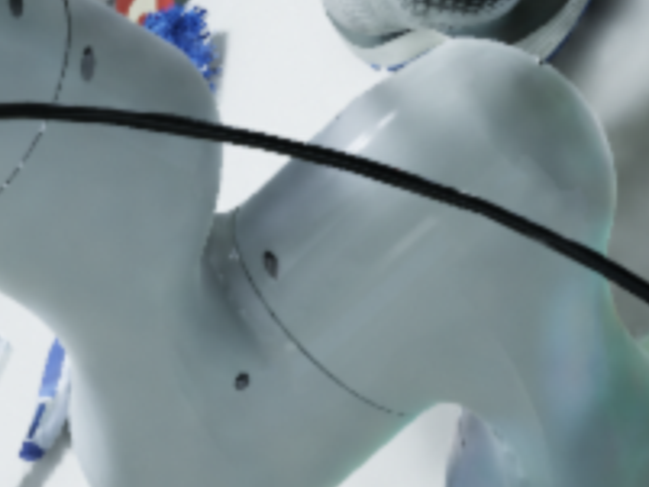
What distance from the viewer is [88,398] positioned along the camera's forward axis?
4.032ft

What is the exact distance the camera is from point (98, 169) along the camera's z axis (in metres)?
1.111

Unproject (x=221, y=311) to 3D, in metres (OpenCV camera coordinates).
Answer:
(-0.039, 0.026, 1.200)

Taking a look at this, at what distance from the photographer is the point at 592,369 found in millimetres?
1239

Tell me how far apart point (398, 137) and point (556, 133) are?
59 mm

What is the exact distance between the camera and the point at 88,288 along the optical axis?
1.142 metres

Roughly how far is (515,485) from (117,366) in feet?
0.584

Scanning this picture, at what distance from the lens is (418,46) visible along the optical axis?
1837mm

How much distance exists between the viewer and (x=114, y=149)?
1114 millimetres

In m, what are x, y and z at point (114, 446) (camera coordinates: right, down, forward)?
(-0.082, 0.079, 1.234)

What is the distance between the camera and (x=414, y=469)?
1.630 metres

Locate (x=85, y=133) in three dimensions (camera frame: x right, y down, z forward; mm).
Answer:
(-83, -38, 1105)

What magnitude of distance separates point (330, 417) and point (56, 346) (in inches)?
29.83

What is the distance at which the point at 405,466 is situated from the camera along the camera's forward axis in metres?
1.638

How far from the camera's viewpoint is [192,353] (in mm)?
1179

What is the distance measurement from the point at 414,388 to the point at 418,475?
41.4cm
